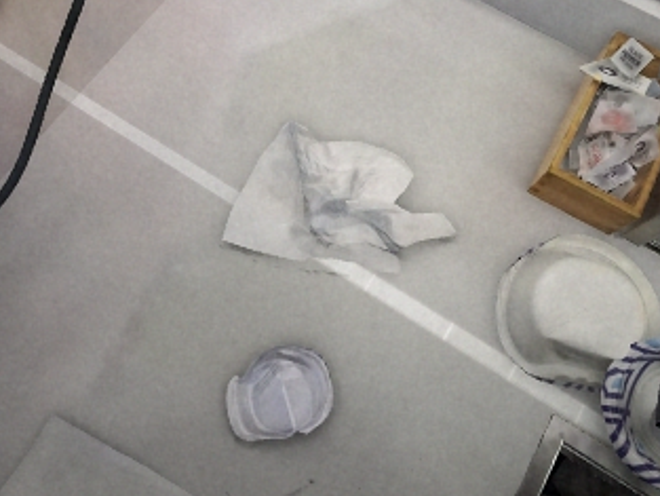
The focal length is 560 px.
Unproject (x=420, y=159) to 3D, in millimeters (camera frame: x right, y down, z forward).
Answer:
(95, -94, 571)

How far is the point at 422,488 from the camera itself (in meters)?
0.501

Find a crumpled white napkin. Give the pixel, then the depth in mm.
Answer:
(304,176), 546 mm

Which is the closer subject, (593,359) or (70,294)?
(593,359)

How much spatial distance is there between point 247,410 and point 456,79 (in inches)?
15.53

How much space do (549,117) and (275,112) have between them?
294mm

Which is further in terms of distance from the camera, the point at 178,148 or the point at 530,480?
the point at 178,148

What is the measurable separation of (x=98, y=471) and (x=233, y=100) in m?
0.366

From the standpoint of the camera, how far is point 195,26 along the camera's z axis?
613mm

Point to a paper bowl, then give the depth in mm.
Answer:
(572, 309), 496 mm

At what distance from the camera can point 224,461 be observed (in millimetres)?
509

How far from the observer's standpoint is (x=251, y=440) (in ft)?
1.631

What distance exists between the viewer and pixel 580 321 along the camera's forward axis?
0.493 metres

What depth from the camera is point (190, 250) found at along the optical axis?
1.813 ft

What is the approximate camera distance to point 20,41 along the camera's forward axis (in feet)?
2.007

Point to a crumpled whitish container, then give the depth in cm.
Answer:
(300,389), 51.1 cm

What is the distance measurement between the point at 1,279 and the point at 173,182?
18.1 centimetres

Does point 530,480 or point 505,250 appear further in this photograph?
point 505,250

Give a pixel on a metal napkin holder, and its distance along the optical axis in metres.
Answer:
[656,216], 0.481 metres

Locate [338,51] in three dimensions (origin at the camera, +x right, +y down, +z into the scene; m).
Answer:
(0.010, -0.221, 0.602)

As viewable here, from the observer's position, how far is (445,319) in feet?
1.748
